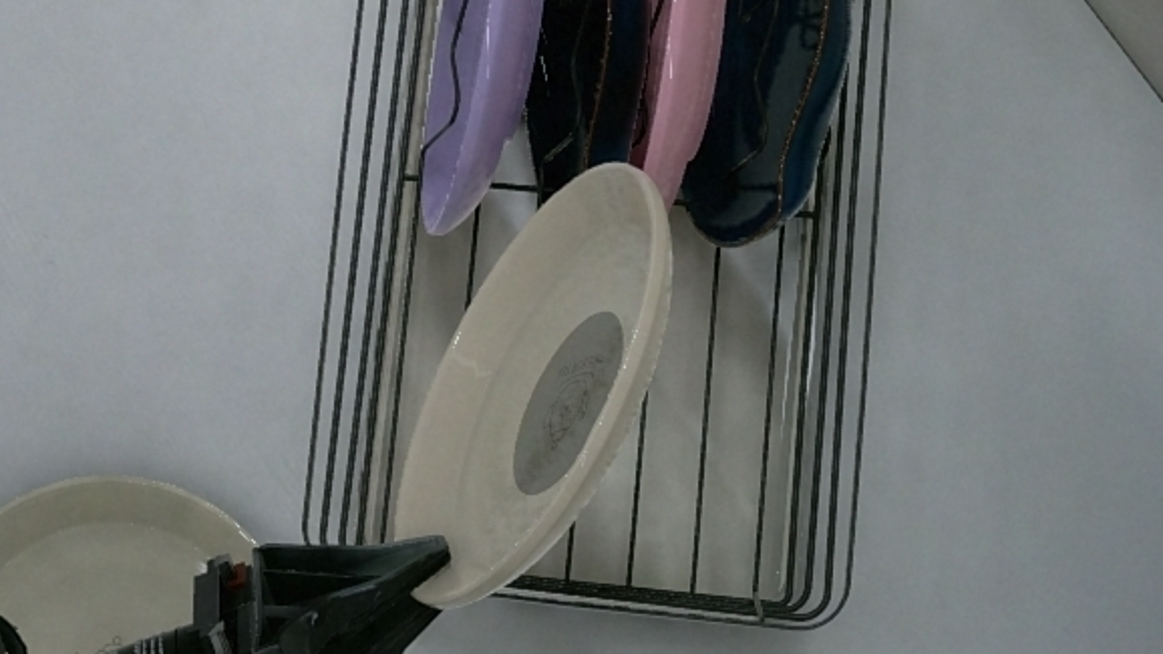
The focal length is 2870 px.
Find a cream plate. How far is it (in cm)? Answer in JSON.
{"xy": [489, 437], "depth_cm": 125.4}
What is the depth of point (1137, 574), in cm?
142.0
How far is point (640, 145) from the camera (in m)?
1.437
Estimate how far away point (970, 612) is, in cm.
142.0
